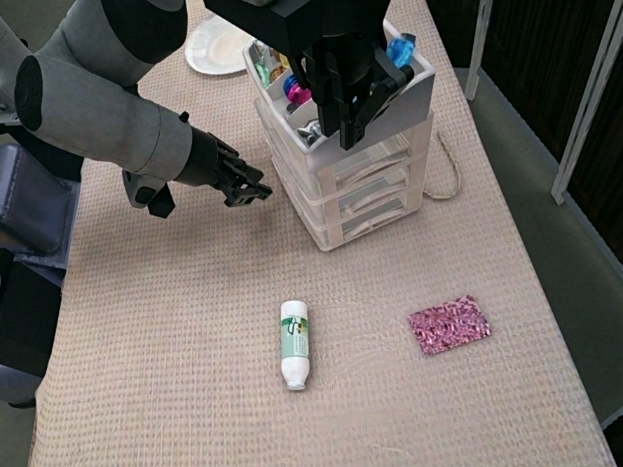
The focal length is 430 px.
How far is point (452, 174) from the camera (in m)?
0.646
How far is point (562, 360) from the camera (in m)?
0.502
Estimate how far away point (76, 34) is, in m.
0.442
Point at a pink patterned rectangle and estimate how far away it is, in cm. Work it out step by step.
Position in the image: (466, 325)
Edge pixels: (415, 336), (482, 313)
Apparent size = sqrt((482 - 415)^2 + (336 - 313)^2) = 71 px
True size ≈ 8.7 cm
Depth = focal length * true size / apparent size = 430 * 8.7 / 71 = 52.7 cm
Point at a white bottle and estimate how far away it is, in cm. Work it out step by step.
Position in the image: (293, 339)
Edge pixels: (295, 300), (295, 384)
Apparent size = 384 - 300 = 84 px
True size ≈ 10.8 cm
Depth = focal length * true size / apparent size = 430 * 10.8 / 84 = 55.3 cm
